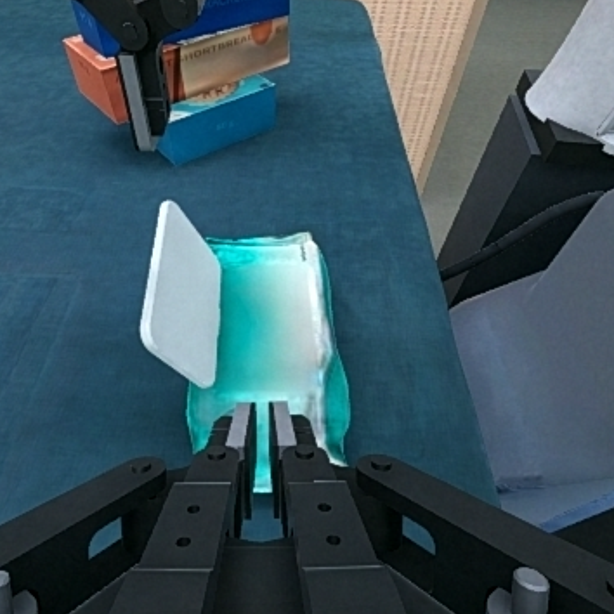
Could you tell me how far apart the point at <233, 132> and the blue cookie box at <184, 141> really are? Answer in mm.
61 mm

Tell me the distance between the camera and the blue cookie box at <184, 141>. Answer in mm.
440 mm

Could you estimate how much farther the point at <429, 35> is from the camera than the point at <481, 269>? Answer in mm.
539 mm

